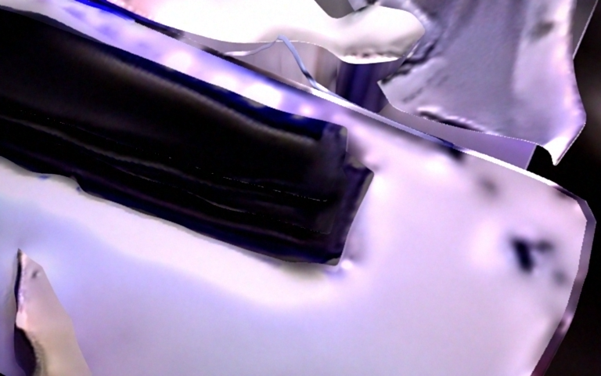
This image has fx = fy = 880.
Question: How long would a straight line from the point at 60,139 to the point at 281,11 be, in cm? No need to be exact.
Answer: 35

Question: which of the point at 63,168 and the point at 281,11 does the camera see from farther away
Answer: point at 281,11

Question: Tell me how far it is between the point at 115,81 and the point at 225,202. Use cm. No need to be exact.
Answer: 21

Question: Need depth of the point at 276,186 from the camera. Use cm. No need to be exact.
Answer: 94

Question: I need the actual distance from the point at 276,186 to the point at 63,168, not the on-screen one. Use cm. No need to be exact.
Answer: 24

